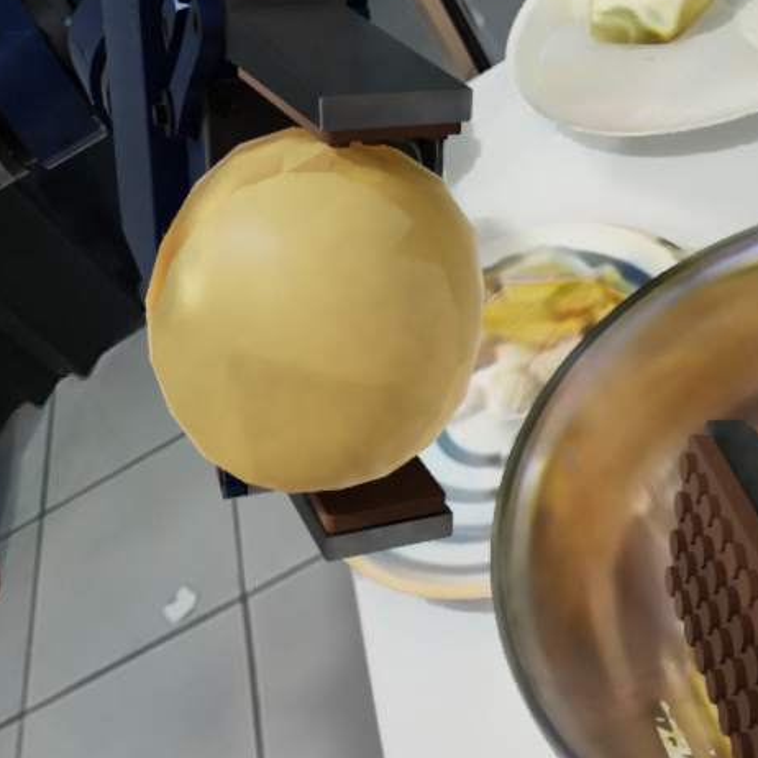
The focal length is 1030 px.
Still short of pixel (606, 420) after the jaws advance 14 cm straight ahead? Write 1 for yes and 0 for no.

1

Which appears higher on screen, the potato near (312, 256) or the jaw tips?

In the image, the potato near (312, 256) appears higher than the jaw tips.

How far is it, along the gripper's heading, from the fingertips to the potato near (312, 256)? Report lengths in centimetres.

I'd say 1.8 cm.

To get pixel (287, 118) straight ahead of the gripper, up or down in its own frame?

Move the gripper up.

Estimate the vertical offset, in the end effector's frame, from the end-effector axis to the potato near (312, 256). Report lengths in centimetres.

You'd move 1.9 cm up.

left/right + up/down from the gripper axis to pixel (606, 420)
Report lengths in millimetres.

You'd move 82 mm right and 109 mm down.

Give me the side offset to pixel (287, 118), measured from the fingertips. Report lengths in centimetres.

About 1.5 cm left, I think.

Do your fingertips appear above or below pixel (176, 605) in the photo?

The fingertips appear above pixel (176, 605) in the photo.

